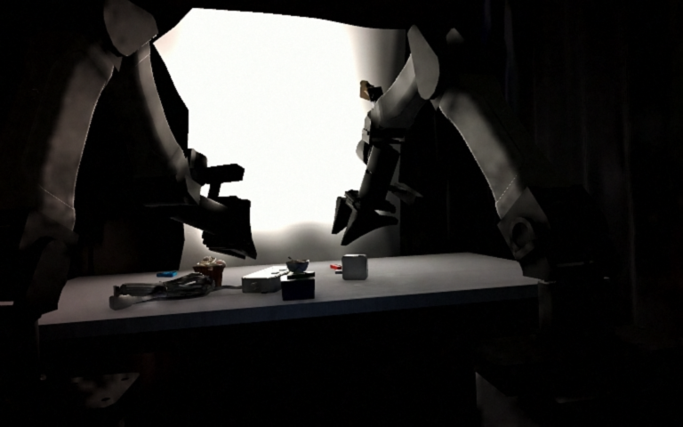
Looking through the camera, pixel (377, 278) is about 0.932 m away.
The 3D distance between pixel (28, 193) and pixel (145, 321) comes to 0.381 m.
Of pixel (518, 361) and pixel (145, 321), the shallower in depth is pixel (518, 361).
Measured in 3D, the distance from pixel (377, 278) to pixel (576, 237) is 0.575 m.
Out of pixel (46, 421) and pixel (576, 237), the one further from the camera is pixel (576, 237).
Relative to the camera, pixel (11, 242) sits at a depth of 0.319 m.
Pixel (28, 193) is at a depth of 0.340 m.
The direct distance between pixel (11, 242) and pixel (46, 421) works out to 0.134 m.
